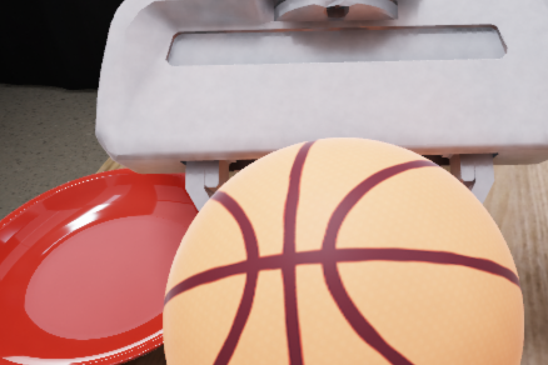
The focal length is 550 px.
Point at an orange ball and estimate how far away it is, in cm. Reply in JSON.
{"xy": [369, 258], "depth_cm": 13.5}
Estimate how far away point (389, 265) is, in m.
0.135
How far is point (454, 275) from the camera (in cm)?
14.1
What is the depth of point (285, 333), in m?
0.131
